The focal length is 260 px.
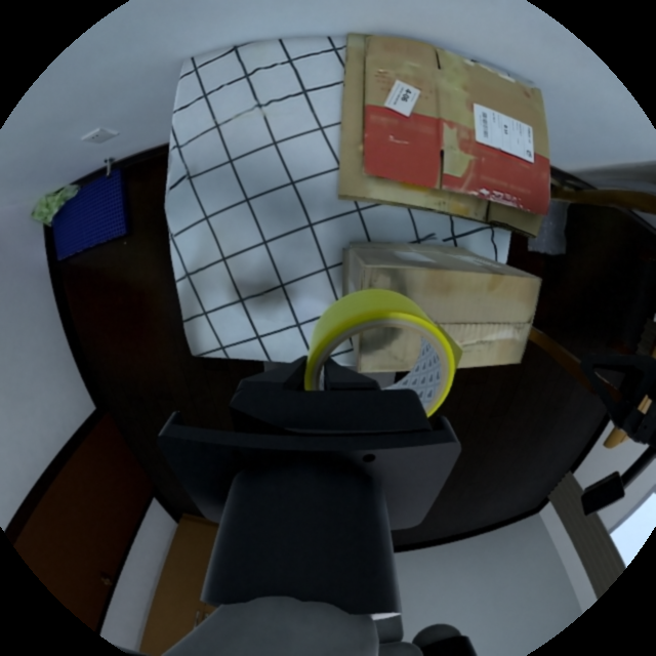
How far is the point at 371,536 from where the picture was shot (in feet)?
0.176

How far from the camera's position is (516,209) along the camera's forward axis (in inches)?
13.76

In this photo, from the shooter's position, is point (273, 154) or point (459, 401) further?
point (459, 401)

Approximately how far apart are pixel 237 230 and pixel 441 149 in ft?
1.116

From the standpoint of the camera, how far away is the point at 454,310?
9.20 inches

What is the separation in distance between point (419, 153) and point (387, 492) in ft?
1.331

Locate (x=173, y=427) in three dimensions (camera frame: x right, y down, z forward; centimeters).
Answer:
(-5.1, 3.3, 7.3)

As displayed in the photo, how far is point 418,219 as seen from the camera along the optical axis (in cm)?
37.5

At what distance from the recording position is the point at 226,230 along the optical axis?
381mm

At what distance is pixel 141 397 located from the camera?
120.9 cm

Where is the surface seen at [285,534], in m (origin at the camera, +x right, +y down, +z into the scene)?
(-0.010, 0.049, 0.049)

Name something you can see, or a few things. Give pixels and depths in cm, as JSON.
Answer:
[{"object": "wooden furniture", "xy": [595, 197], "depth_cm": 53.0}, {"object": "flattened cardboard box", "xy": [435, 105], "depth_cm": 27.5}, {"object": "blue plastic grid mat", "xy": [83, 213], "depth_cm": 77.2}, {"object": "green cloth", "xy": [72, 190], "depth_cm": 68.5}, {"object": "white checkered tablecloth", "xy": [223, 154], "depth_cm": 33.0}]

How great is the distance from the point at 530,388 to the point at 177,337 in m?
1.884

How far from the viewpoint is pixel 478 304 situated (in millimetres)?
231

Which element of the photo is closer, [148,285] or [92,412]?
[148,285]

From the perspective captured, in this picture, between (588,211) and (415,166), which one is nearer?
(415,166)

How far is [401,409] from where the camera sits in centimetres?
8.4

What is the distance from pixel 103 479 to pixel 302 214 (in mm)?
1942
